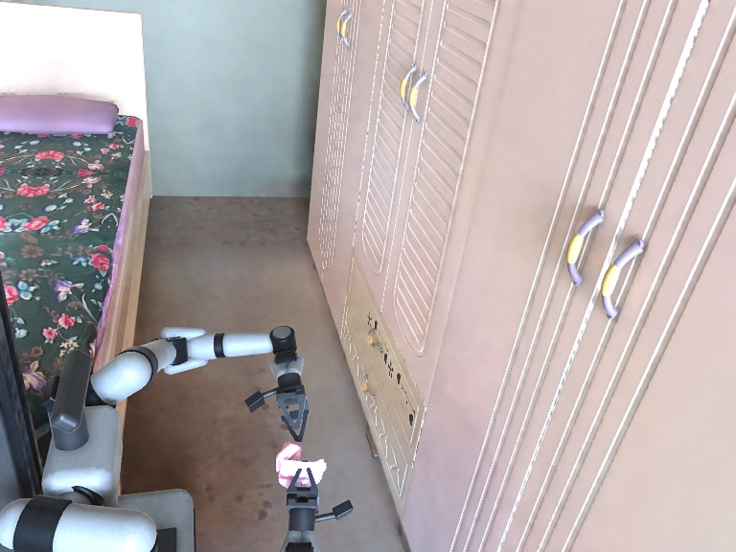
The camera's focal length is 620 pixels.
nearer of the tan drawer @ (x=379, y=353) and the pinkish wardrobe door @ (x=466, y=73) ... The pinkish wardrobe door
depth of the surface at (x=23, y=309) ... 1.67 metres
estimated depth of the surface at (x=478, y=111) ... 1.18 metres
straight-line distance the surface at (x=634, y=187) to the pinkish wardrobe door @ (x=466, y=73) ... 0.56 metres
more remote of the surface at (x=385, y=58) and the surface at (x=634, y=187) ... The surface at (x=385, y=58)
